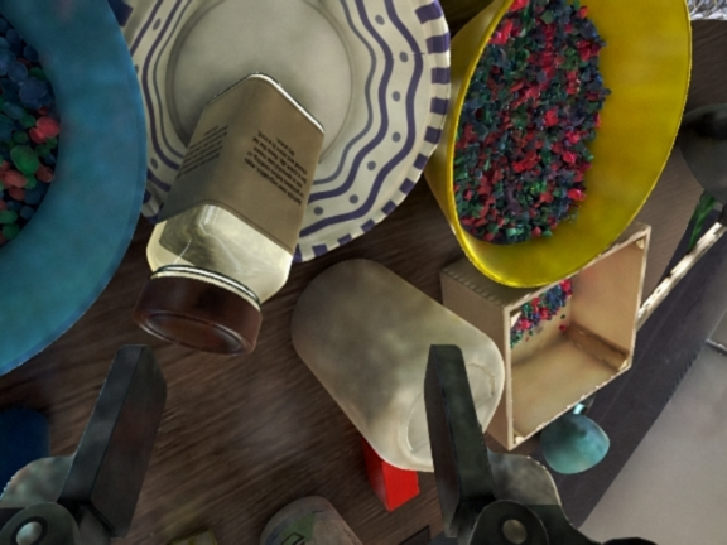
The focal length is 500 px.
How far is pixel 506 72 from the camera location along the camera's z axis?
0.917 ft

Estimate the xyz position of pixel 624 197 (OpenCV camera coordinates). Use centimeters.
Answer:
(16.4, -4.7, 32.5)

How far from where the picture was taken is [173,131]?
0.22 meters

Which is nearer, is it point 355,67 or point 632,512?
point 355,67

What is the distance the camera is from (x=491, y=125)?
278 millimetres

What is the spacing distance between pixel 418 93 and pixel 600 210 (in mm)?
166

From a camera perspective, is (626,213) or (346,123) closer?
(346,123)

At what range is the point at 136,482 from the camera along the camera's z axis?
11.0 centimetres

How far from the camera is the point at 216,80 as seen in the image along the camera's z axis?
0.22 meters

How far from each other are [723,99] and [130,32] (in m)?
0.48

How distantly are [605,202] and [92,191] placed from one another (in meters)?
0.29

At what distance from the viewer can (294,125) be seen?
0.21 metres

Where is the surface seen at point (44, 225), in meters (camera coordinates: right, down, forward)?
(-0.122, -0.018, 0.186)

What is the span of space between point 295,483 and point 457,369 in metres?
0.28

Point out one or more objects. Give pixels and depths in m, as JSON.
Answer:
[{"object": "teal scoop", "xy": [569, 432], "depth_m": 0.477}, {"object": "jar", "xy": [237, 187], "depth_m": 0.176}]

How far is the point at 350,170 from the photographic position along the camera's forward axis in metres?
0.26

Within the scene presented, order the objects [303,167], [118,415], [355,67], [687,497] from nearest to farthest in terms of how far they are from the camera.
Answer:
[118,415] → [303,167] → [355,67] → [687,497]

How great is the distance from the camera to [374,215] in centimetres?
25.0
